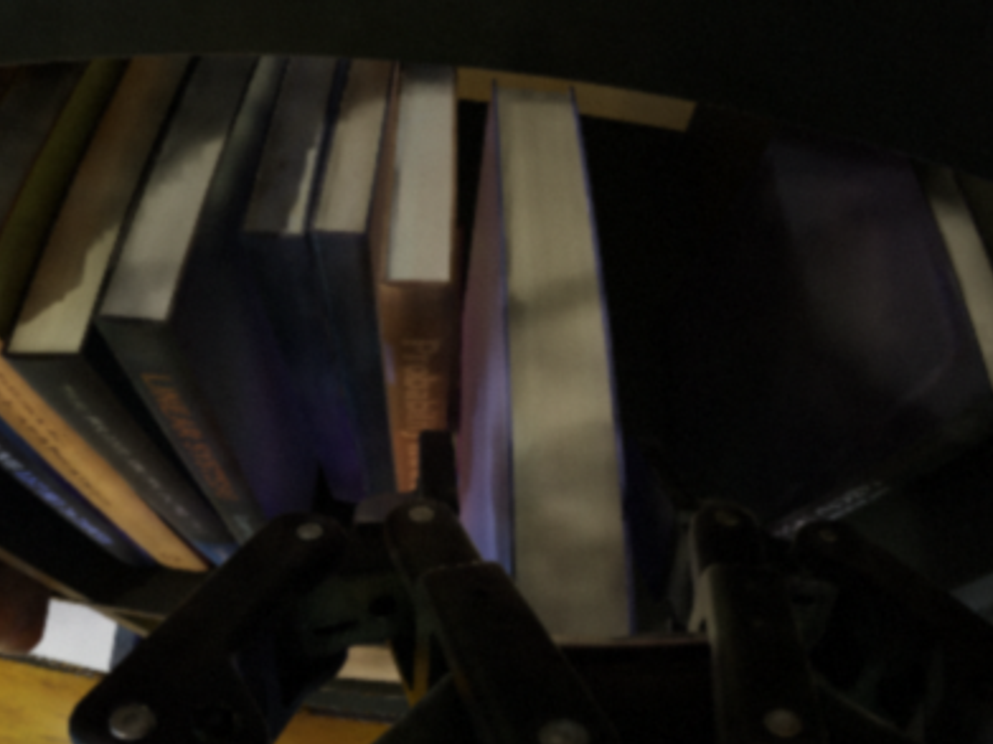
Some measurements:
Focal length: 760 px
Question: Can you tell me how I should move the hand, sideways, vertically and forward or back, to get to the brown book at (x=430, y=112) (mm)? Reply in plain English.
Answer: Estimate: 23 mm left, 80 mm up and 57 mm forward.

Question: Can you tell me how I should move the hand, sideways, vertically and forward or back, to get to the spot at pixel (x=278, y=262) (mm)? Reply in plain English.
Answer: Estimate: 65 mm left, 40 mm up and 46 mm forward.

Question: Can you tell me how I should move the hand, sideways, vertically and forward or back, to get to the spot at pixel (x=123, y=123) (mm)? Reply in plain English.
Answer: Estimate: 114 mm left, 82 mm up and 63 mm forward.

